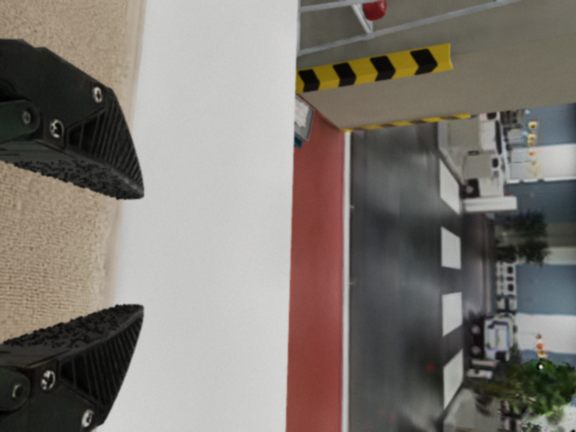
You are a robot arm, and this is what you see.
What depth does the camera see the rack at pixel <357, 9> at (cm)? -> 194.1 centimeters
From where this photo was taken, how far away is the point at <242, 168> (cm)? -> 51.0 centimeters
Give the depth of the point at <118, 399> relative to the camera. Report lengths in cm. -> 35.4 centimeters
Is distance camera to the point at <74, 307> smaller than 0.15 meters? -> no
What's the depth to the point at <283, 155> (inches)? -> 23.3 inches
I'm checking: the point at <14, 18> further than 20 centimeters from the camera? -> yes
